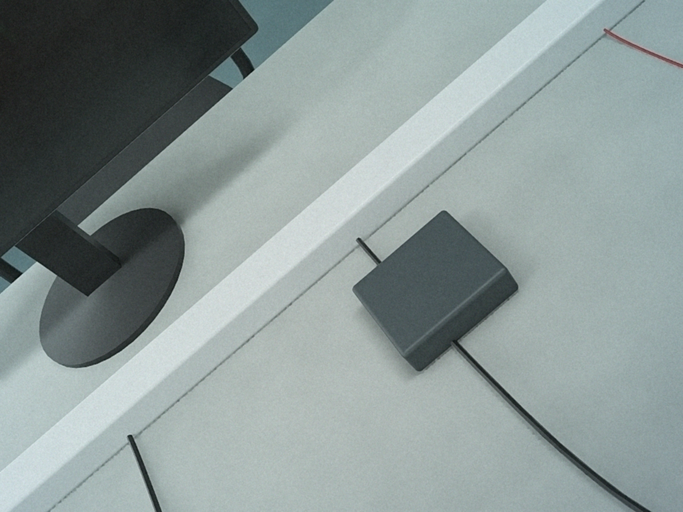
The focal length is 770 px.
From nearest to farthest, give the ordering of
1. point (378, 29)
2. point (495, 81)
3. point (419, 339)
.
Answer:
point (419, 339), point (495, 81), point (378, 29)

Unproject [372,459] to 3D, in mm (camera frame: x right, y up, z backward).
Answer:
(23, -147, -557)

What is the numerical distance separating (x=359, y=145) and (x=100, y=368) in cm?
34.5

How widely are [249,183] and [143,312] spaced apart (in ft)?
0.577

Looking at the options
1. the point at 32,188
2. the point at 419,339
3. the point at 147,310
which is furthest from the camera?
the point at 147,310

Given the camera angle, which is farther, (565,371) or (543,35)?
(543,35)

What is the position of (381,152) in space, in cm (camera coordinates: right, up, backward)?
(3.5, 9.3, -68.5)

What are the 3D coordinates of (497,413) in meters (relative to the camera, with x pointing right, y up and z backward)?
(0.107, -0.108, -0.526)

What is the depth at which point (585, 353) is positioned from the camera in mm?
517

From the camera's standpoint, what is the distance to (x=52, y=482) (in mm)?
680

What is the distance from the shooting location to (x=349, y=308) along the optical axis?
0.649 m

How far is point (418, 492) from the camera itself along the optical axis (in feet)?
1.719

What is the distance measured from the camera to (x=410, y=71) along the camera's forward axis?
78.6 centimetres

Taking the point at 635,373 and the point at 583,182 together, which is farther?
the point at 583,182

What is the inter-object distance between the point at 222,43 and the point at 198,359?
0.290 meters

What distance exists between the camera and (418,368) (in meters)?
0.570

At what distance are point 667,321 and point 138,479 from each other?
448 millimetres

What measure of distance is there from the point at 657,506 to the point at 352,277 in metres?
0.310

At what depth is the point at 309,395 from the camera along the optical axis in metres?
0.619

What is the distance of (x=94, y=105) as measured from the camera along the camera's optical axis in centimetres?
68.8

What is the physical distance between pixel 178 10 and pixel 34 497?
0.449 m

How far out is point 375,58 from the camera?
2.724 feet

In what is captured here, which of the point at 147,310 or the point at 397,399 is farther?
the point at 147,310
